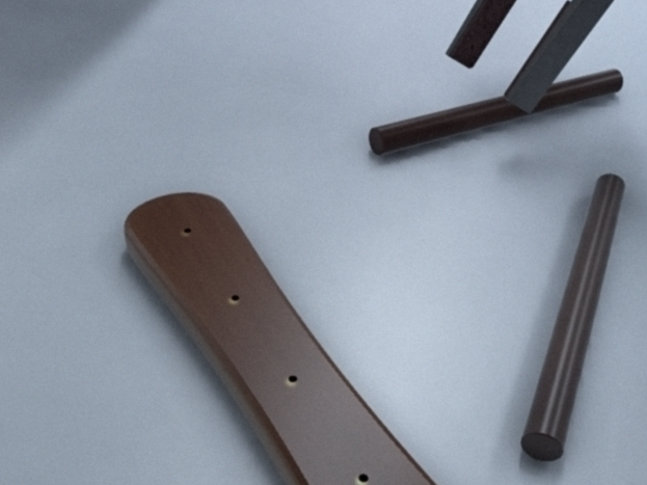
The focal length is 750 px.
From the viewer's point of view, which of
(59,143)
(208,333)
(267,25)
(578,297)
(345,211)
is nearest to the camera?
(208,333)

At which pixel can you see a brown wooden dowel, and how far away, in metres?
(467, 120), 0.416 metres

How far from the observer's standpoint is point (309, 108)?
0.439 meters

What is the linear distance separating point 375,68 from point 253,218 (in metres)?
0.172

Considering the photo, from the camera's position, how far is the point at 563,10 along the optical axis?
0.374m

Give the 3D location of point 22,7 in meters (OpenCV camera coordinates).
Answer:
(-0.198, -0.153, 0.519)

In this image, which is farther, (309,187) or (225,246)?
(309,187)

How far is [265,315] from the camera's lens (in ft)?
0.941

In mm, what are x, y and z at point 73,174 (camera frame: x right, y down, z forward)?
(-122, -32, 377)

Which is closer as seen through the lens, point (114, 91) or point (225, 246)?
point (225, 246)

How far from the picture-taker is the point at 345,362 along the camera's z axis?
289mm

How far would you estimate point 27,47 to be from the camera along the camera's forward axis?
0.477 m

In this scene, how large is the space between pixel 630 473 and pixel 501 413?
1.95 inches

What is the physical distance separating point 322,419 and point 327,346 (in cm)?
5.0

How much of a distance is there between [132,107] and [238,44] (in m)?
0.100

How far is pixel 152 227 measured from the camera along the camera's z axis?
32.4cm

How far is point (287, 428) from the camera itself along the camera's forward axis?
0.246 meters

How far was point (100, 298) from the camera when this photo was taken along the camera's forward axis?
1.021 ft
